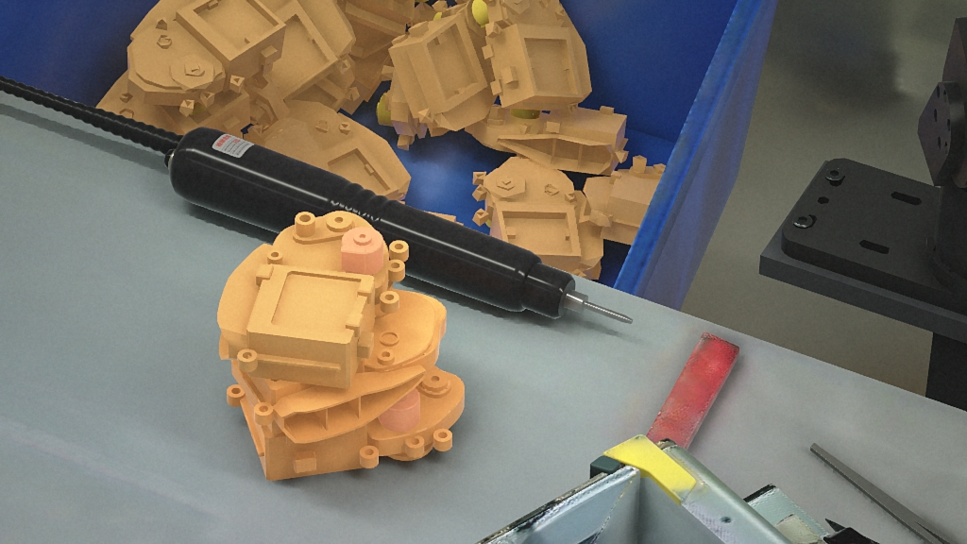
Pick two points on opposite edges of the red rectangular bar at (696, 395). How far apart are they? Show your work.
Physical span ~ 2.0 cm
Opposite edges: (675, 383), (712, 404)
Apparent span = sqrt((712 - 675)**2 + (404 - 383)**2) = 43 px
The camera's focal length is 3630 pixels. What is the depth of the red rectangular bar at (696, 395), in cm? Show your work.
Distance from the camera = focal length * physical span / apparent span = 3630 * 2.0 / 43 = 168.8 cm
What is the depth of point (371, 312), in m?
1.607
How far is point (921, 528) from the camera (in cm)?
160.2
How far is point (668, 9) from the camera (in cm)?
218.9
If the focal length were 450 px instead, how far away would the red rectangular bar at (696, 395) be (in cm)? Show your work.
Distance from the camera = focal length * physical span / apparent span = 450 * 2.0 / 43 = 20.9 cm
